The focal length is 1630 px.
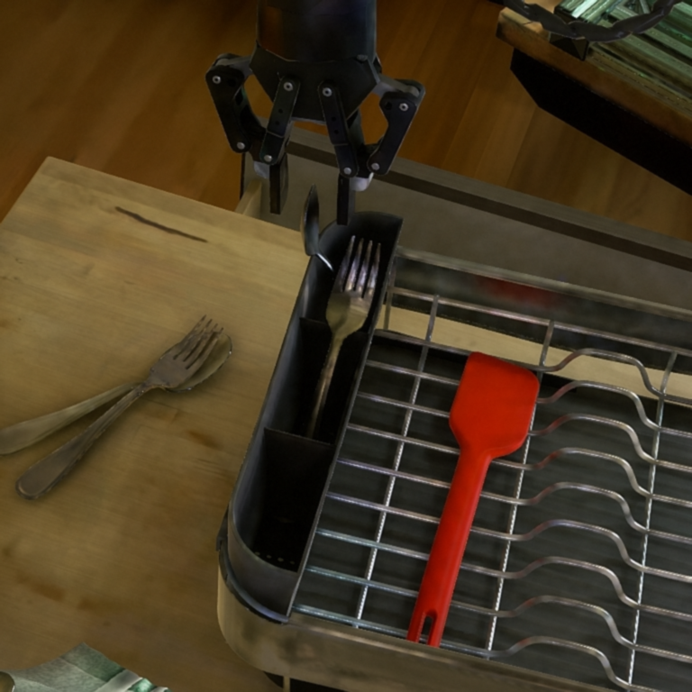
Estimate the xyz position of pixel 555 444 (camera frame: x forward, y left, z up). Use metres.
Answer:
(1.178, -0.152, -0.071)

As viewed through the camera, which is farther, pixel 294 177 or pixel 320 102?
pixel 294 177

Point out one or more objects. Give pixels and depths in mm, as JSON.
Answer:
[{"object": "red spatula", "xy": [502, 399], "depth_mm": 1157}, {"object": "silver spoon", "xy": [312, 244], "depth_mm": 1092}, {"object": "silver fork", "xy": [35, 477], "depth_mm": 1146}, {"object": "dish rack", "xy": [575, 310], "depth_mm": 1169}]

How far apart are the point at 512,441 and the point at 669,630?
16.6 cm

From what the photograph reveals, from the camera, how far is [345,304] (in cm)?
107.1

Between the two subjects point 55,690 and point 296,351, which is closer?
point 55,690

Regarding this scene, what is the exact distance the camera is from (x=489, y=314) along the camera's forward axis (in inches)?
46.93

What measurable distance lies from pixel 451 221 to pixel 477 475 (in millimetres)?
402

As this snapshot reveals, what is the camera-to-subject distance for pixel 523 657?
1.058 metres

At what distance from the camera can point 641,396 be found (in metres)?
1.204

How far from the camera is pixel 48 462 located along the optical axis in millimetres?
1154

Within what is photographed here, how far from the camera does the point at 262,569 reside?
3.080 ft

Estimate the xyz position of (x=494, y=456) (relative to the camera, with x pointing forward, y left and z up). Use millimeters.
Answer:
(1127, -103, -76)

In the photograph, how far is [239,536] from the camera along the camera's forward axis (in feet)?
3.108

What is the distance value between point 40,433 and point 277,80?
328 mm

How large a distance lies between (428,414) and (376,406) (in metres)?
0.039

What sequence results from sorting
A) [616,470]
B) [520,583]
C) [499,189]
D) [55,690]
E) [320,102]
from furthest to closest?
[499,189] → [616,470] → [520,583] → [320,102] → [55,690]

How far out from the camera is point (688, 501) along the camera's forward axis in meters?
1.122
